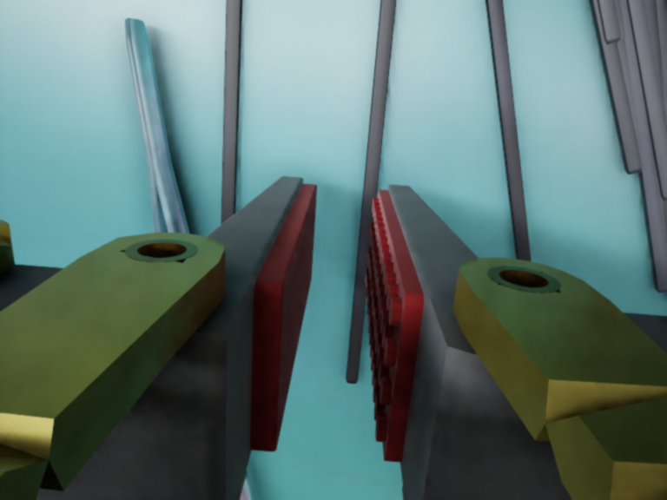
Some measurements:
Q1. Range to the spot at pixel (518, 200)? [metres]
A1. 0.125m

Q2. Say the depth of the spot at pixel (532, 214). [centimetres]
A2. 12.8cm

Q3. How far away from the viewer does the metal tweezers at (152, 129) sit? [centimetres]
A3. 11.5cm

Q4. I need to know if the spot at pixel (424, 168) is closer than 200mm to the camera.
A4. yes

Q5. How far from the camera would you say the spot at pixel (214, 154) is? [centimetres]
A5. 12.6cm

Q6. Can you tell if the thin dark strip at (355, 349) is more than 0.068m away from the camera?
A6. yes

